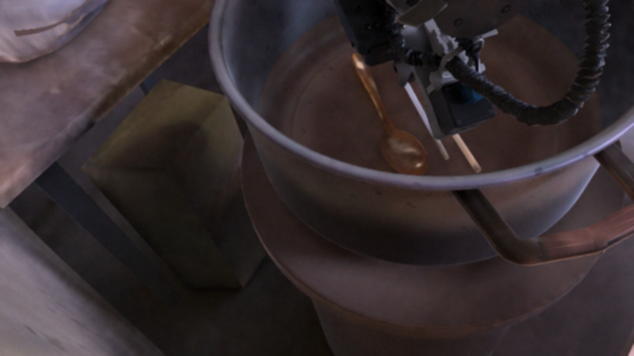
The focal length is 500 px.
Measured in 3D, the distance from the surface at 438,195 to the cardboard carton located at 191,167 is 16 inches.
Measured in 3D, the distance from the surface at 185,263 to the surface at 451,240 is 23 inches.
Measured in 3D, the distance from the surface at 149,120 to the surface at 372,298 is 15 inches.
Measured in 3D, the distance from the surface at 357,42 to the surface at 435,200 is 5 inches.
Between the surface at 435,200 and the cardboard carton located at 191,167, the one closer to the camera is the surface at 435,200.
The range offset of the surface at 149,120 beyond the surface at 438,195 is 14 inches.
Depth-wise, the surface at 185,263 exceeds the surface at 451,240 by 19 inches.
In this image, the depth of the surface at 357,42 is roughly 14 inches.
